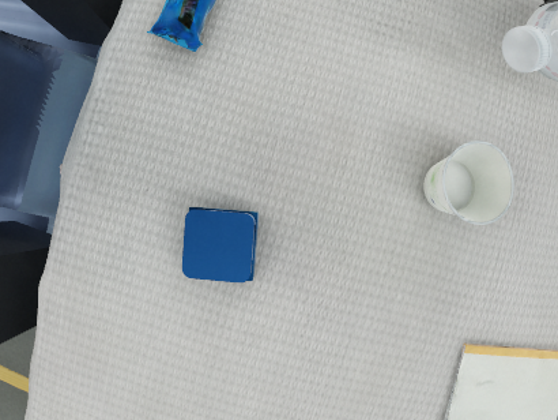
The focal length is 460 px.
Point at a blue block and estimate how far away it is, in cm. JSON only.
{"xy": [229, 254], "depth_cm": 38.4}
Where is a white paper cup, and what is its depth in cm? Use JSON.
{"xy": [466, 180], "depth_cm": 44.2}
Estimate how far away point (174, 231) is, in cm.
44.3
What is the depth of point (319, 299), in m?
0.45
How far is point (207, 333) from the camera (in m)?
0.45
